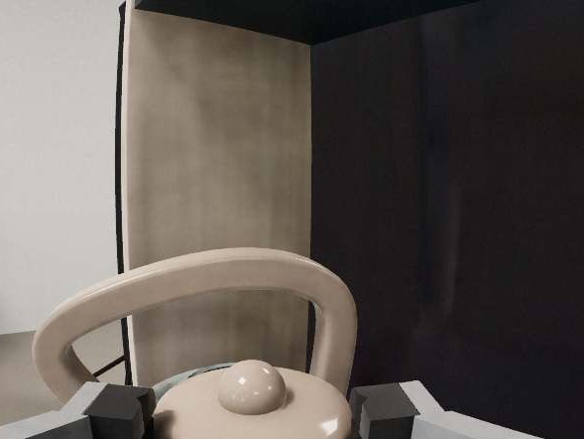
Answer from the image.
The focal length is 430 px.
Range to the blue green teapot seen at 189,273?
129 millimeters

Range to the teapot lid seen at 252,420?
81 millimeters

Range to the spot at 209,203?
224 millimeters

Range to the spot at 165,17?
195 millimeters

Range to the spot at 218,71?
219 millimeters

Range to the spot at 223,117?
224 millimeters

